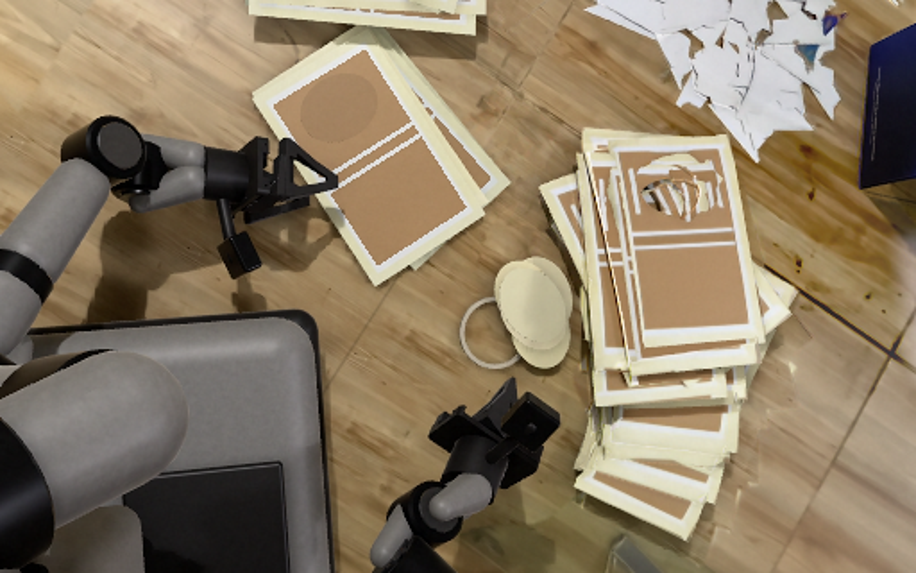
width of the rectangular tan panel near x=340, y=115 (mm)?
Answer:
95 mm
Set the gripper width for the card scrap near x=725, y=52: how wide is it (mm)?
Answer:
84 mm
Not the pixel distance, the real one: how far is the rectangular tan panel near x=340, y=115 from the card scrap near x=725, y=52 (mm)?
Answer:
502 mm
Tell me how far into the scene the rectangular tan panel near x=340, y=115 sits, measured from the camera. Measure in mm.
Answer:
1089 mm
